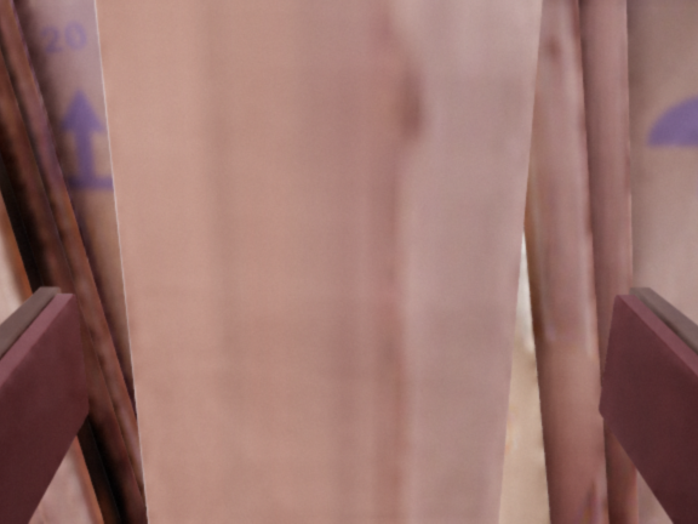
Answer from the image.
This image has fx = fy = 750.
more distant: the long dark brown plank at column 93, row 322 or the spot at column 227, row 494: The long dark brown plank at column 93, row 322
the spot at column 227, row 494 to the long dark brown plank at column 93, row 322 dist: 6.8 in
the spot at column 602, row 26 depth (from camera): 9.4 in
